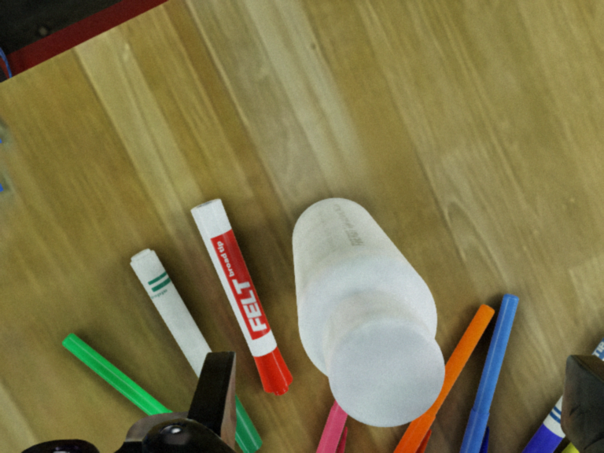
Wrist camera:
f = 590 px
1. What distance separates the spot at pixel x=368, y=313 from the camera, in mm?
Estimated at 172 mm.
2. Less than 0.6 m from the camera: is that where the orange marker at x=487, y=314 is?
yep
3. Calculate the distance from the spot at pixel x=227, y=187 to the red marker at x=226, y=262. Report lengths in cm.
Straight line: 4.3 cm.
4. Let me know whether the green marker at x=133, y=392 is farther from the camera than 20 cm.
yep
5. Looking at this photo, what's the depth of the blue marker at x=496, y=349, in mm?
350 mm or so.
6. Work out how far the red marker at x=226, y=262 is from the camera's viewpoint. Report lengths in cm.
Its depth is about 32.7 cm.
